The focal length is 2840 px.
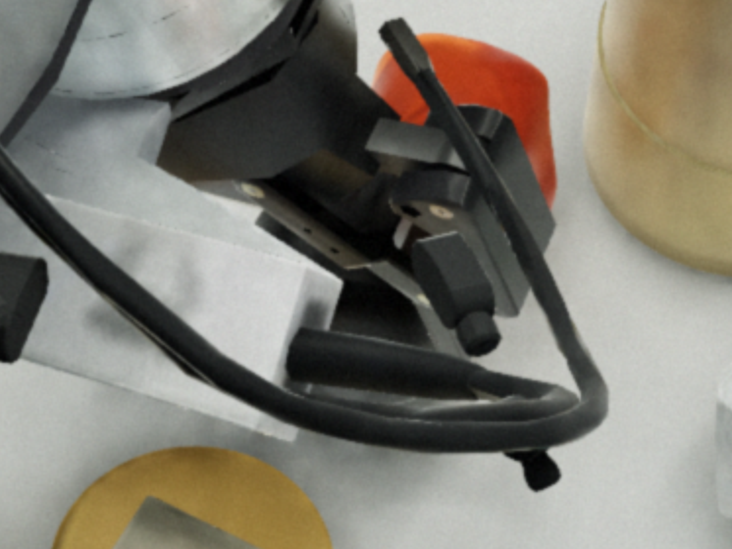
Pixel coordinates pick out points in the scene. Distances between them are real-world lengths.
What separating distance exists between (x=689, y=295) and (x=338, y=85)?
19.8 centimetres

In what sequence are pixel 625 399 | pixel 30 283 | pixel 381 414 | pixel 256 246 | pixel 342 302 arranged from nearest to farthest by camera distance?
pixel 30 283
pixel 381 414
pixel 256 246
pixel 342 302
pixel 625 399

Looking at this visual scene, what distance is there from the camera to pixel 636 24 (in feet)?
2.49

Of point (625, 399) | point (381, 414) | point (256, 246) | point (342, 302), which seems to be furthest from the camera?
point (625, 399)

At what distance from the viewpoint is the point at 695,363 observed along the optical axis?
79.9cm

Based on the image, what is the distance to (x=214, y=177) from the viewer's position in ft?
2.14

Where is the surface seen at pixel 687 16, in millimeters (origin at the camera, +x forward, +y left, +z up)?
(735, -83, 67)

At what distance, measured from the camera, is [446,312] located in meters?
0.40

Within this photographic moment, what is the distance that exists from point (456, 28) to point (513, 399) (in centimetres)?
40.0

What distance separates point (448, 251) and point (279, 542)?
34.9cm

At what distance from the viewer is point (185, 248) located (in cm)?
57.5

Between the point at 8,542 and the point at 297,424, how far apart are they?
358mm

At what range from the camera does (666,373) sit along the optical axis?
79.7cm

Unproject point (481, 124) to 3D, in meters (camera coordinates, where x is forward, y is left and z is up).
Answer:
(0.659, -0.027, 0.035)

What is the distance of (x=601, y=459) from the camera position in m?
0.78

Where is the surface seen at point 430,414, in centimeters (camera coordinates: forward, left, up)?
(44.6, -1.0, -2.2)

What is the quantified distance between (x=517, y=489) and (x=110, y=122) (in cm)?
21.9

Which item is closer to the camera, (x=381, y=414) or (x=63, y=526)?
(x=381, y=414)

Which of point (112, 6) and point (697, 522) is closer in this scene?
point (112, 6)

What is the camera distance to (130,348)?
0.58 metres

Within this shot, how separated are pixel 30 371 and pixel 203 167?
0.533 ft

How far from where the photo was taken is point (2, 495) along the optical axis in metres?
0.77

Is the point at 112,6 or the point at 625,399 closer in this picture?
the point at 112,6
